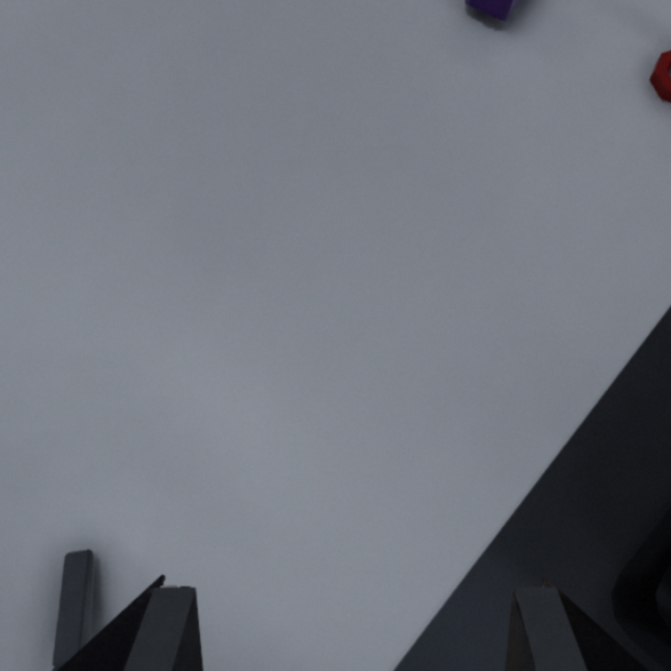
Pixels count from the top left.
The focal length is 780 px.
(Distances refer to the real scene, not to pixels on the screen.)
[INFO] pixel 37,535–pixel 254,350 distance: 72 mm
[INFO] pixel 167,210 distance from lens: 227 mm
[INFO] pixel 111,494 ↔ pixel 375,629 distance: 74 mm
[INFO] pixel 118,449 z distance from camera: 202 mm
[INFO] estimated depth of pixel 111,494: 198 mm
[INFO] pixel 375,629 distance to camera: 188 mm
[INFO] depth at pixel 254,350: 212 mm
